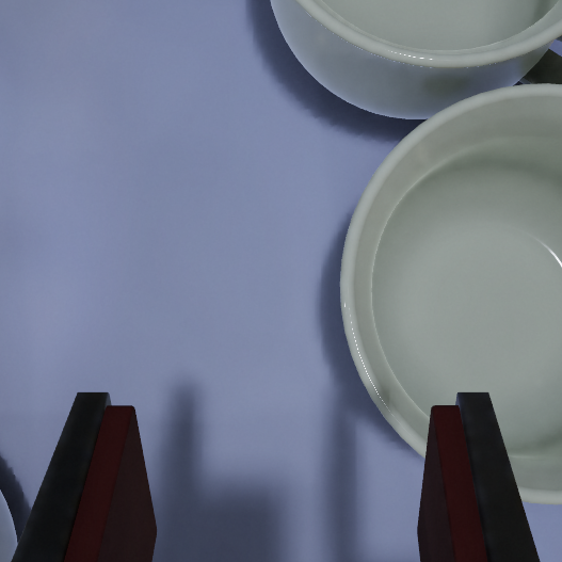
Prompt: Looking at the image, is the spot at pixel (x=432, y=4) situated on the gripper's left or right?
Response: Right

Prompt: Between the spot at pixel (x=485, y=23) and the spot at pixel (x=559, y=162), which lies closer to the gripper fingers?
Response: The spot at pixel (x=559, y=162)

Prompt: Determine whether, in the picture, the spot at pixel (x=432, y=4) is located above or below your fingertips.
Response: Above

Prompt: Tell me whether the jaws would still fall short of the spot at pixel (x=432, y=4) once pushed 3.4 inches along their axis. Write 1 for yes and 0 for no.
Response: 1

